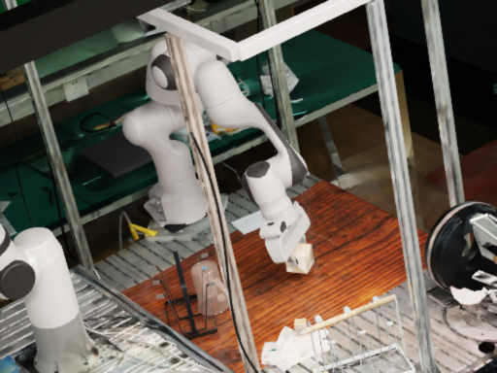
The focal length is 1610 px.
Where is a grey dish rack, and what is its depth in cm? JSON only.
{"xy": [375, 304], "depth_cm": 397.7}
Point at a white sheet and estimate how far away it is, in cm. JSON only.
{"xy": [251, 221], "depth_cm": 480.4}
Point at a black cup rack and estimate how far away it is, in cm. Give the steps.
Pixel: (194, 331)
Edge pixels: (176, 251), (198, 336)
Apparent size = √((198 - 176)² + (336 - 251)²) = 88 px
True size ≈ 24.7 cm
Distance = focal length × true size / apparent size = 1610 × 24.7 / 88 = 451.9 cm
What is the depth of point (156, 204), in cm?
482.8
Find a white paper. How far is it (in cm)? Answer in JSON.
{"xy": [274, 352], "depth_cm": 421.1}
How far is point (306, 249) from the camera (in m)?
4.436
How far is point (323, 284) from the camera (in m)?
4.454
